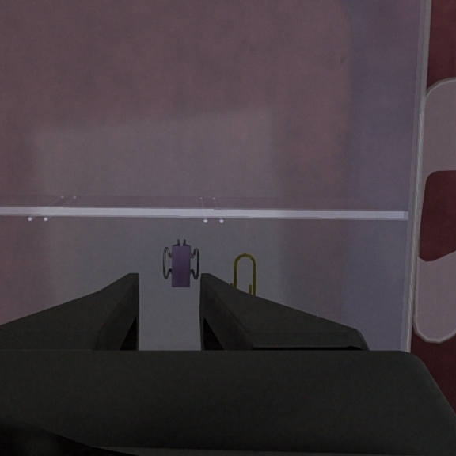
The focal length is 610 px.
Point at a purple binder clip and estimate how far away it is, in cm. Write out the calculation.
Pixel: (184, 260)
Edge pixels: (181, 246), (181, 287)
Size in pixels = 287 - 246 = 41 px
True size ~ 1.3 cm
Distance from the camera = focal length * true size / size in pixels = 610 * 1.3 / 41 = 19.3 cm
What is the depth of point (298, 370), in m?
0.091
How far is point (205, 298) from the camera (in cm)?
15.4
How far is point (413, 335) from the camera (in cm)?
20.4
